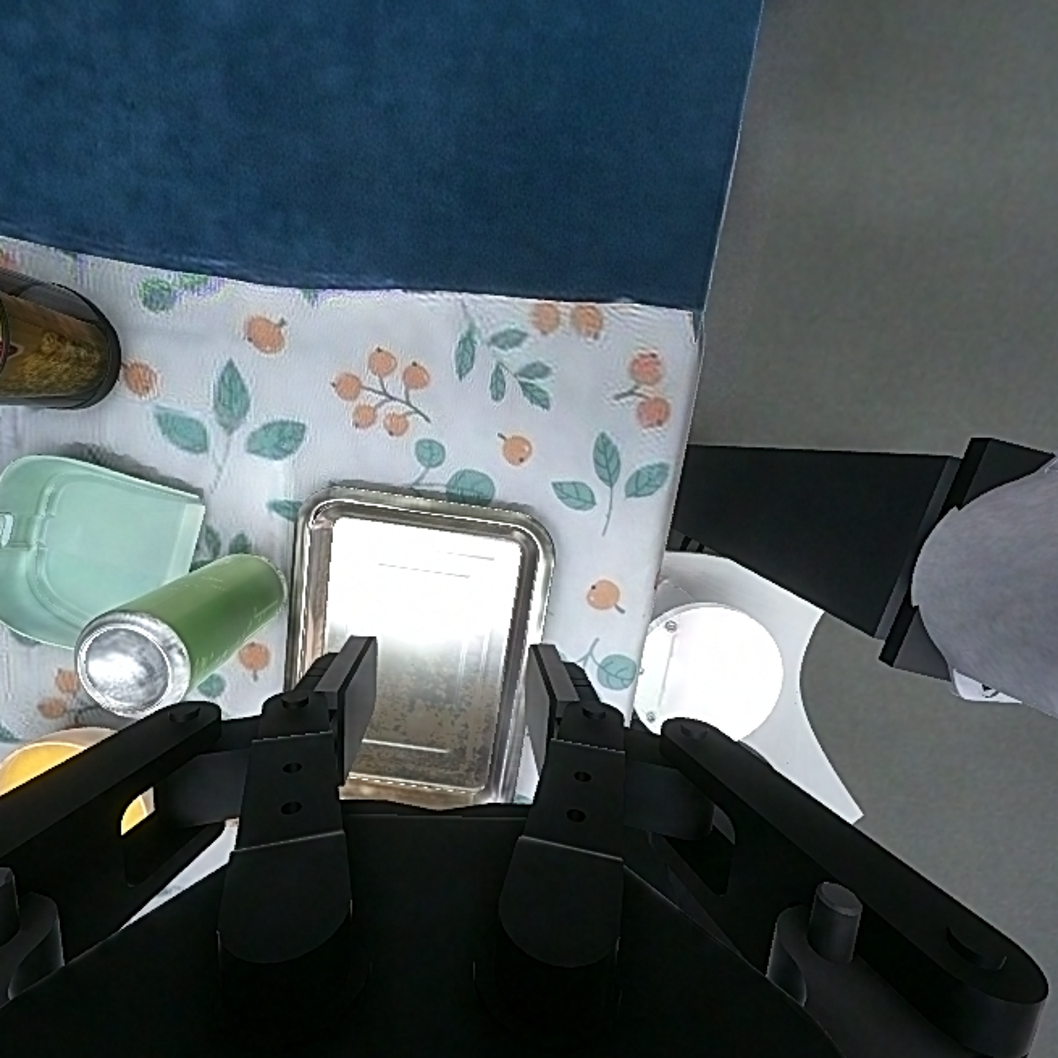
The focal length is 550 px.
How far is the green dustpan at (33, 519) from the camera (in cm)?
39.7
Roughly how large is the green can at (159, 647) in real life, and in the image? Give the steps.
True span ≈ 13.9 cm
Opposite edges: (82, 684), (287, 588)
Span in the image = √((287 - 82)² + (684 - 588)²) = 226 px
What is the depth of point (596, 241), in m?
0.360
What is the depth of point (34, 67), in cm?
34.4
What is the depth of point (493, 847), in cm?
7.4
